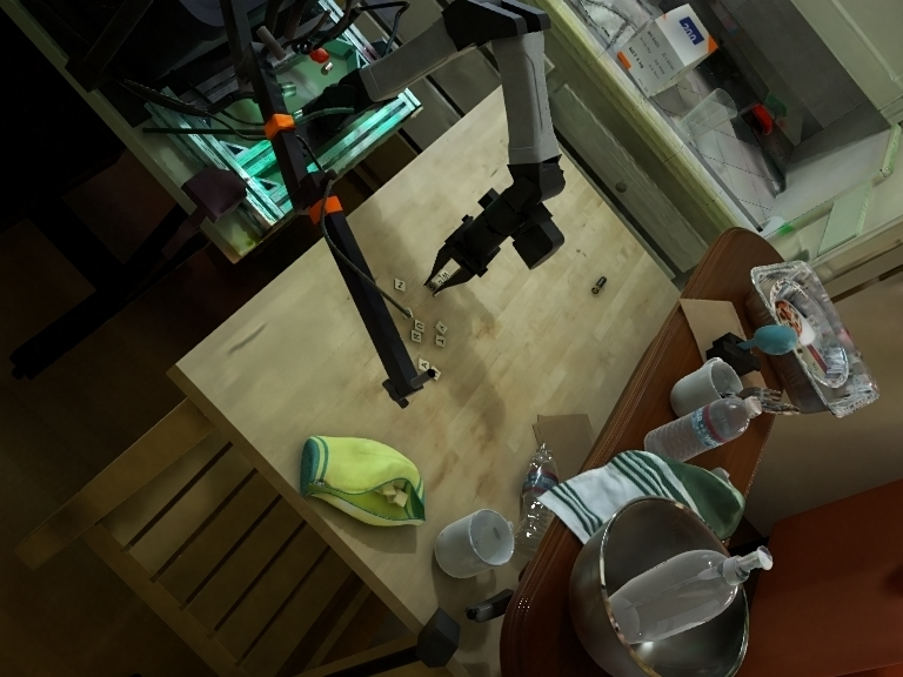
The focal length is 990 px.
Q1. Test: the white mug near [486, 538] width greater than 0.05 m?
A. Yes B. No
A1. A

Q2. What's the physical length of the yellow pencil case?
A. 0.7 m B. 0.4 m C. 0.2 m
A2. C

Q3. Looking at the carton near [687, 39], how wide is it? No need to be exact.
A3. 0.2 m

